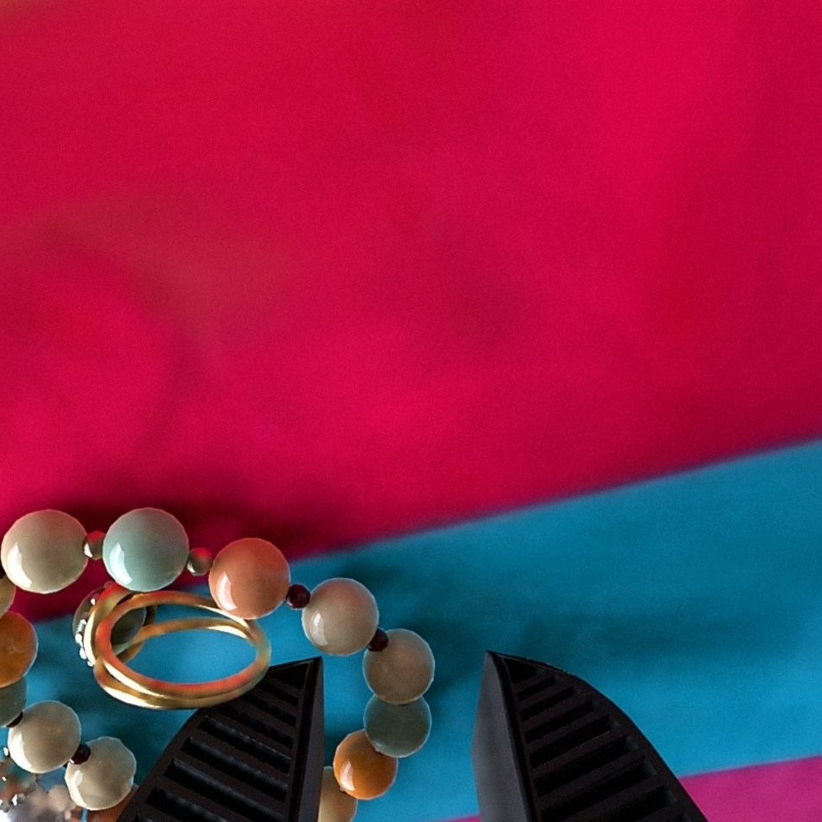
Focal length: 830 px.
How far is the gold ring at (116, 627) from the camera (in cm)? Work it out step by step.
Physical size ≈ 2.4 cm
Edge pixels: (74, 635), (268, 666)
Size in the image = √((268 - 74)² + (666 - 635)²) = 196 px
Depth = focal length · physical size / size in the image = 830 · 2.4 / 196 = 10.2 cm
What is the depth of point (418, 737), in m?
0.114
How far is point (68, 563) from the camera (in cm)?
9.5
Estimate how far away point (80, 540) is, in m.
0.096
